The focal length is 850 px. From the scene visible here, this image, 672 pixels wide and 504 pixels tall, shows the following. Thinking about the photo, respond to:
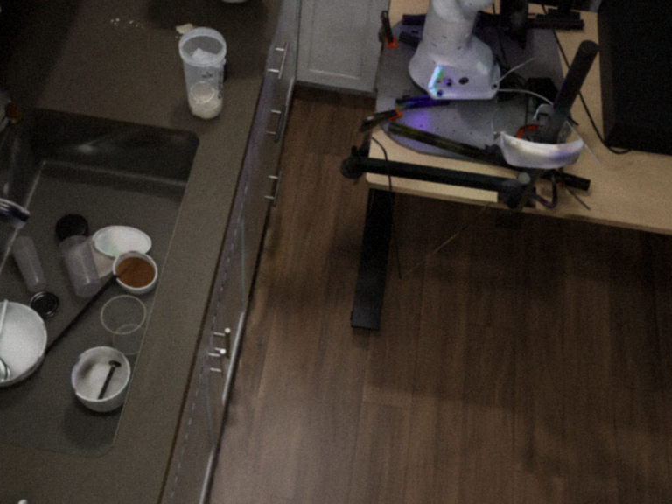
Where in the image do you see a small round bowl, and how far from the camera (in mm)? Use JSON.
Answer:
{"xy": [143, 278], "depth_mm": 1795}

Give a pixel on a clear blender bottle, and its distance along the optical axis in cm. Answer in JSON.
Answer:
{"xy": [206, 66], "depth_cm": 167.8}

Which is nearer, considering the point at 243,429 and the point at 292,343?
the point at 243,429

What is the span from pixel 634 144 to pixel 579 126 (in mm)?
137

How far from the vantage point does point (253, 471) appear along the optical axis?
7.760 feet

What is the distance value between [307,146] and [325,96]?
250 millimetres

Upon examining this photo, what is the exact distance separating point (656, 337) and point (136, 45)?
182.8 cm

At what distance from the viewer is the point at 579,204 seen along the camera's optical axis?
1.953m

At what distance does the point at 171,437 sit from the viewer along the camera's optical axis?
144.0 centimetres

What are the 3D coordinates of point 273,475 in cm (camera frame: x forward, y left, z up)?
(236.4, 17.4, -62.3)

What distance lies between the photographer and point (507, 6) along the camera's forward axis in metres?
2.069

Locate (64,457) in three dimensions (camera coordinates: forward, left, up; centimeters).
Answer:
(140.6, 45.1, -34.1)

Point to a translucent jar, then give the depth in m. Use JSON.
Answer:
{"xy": [85, 281], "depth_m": 1.741}

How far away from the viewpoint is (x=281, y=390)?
98.46 inches

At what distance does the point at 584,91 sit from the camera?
2144mm

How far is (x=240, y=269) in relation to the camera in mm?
2201

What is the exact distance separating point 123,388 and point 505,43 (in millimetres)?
1307

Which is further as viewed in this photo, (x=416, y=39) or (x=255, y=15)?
(x=416, y=39)

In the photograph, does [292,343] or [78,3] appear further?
[292,343]

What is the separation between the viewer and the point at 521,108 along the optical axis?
6.830ft
